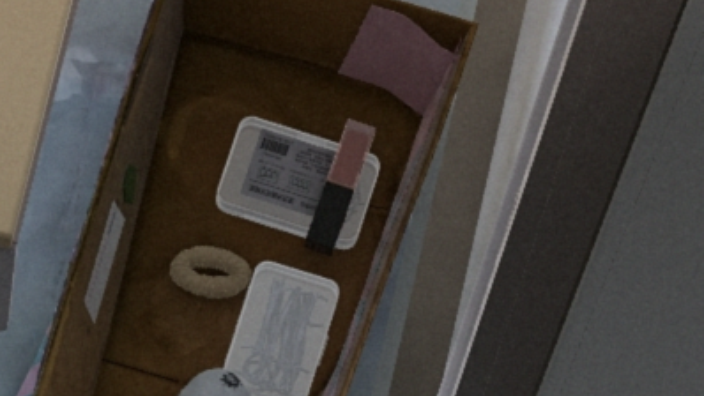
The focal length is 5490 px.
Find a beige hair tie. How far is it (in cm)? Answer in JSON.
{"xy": [243, 269], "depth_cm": 328.0}
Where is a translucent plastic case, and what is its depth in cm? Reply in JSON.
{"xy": [296, 304], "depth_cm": 326.8}
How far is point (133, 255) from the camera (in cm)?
329.6
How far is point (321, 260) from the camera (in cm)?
329.7
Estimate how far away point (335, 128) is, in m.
3.321
